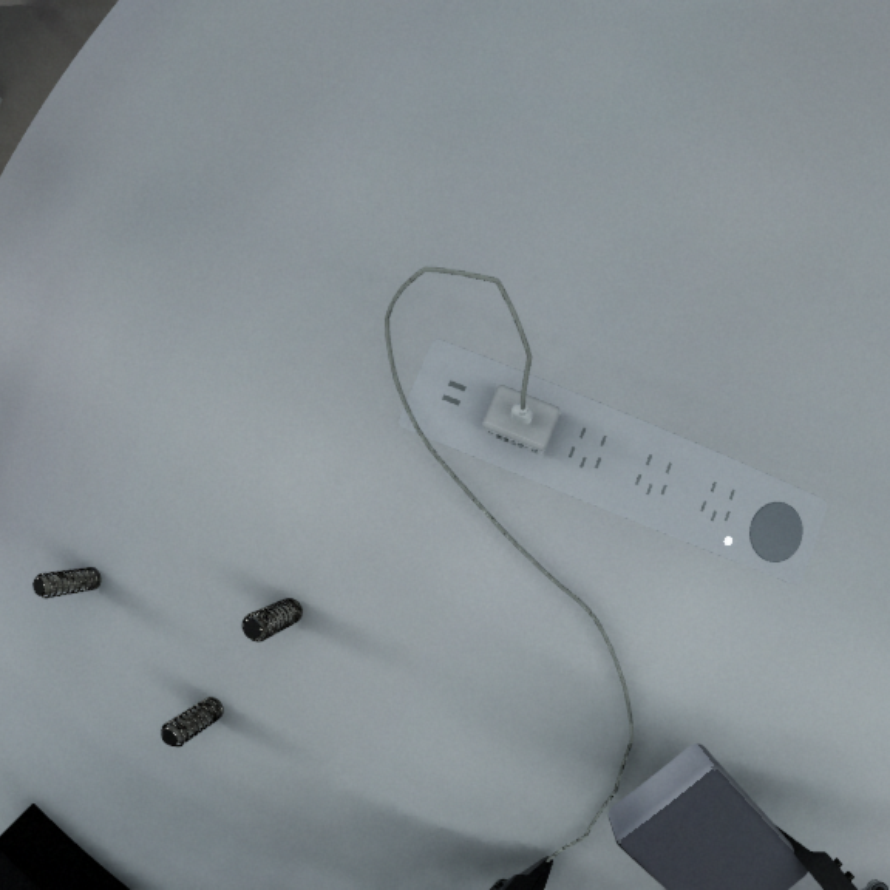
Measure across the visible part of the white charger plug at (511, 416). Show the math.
Physical size ~ 3.6 cm
Endpoints: (488, 407), (552, 432)
Size in the image = sqrt((552 - 488)**2 + (432 - 407)**2) = 69 px
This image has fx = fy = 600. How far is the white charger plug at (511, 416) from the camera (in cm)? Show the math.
Distance = focal length * physical size / size in the image = 600 * 3.6 / 69 = 31.3 cm
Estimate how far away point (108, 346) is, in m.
0.356
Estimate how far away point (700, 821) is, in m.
0.224
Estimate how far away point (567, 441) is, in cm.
34.2
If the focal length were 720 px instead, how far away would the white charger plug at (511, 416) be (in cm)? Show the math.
Distance = focal length * physical size / size in the image = 720 * 3.6 / 69 = 37.6 cm
